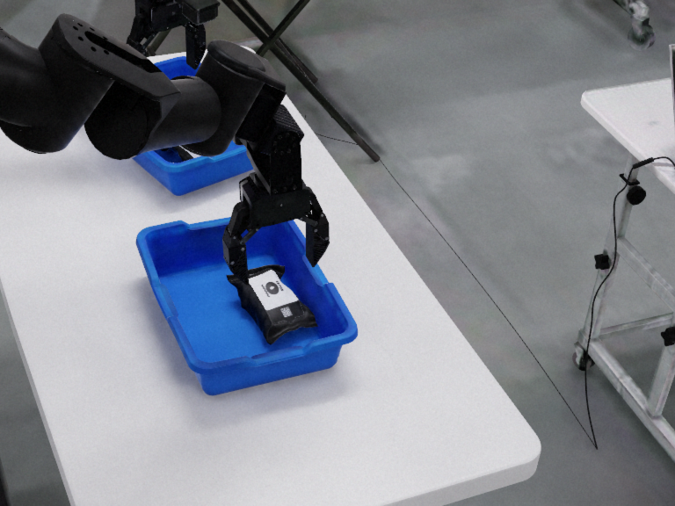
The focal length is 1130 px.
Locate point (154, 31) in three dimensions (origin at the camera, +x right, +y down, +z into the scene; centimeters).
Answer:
(-29.6, -35.8, 182.2)

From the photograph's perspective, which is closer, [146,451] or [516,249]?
[146,451]

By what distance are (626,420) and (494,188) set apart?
3.121 feet

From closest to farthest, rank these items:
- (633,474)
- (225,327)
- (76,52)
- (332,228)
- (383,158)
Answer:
(76,52) < (225,327) < (332,228) < (633,474) < (383,158)

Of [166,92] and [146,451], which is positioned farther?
[146,451]

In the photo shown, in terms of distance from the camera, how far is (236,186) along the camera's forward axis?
1.914 metres

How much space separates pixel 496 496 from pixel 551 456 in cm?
18.3

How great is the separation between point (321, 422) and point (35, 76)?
643 mm

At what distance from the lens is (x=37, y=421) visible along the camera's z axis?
8.166 ft

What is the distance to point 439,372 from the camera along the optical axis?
1.587 m

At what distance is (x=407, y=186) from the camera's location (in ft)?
10.865

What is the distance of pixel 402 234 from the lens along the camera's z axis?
10.239ft

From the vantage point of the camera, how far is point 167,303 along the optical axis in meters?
1.561

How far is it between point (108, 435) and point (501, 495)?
3.876 ft

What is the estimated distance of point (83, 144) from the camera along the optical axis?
6.515 ft

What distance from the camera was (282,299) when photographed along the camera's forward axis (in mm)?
1631

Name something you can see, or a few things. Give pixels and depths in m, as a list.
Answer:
- black packet (272, 310): 1.616 m

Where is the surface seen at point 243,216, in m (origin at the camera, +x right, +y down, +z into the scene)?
(-0.121, -0.047, 1.450)
